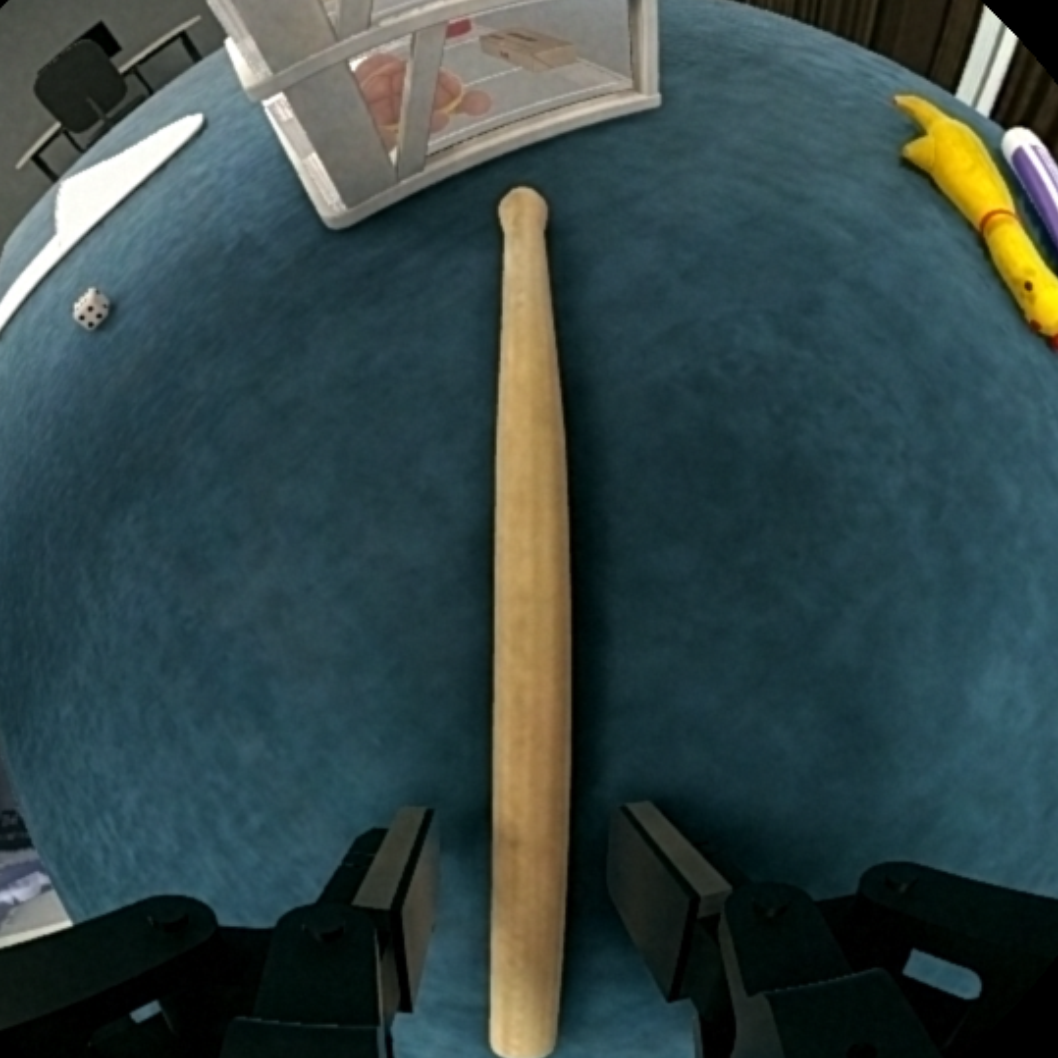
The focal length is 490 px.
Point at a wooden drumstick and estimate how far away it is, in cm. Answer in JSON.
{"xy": [515, 986], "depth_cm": 6.7}
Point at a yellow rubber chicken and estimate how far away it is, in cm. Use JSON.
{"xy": [907, 152], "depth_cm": 11.5}
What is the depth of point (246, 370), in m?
0.14
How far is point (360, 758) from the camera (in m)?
0.10
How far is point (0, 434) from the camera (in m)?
0.19
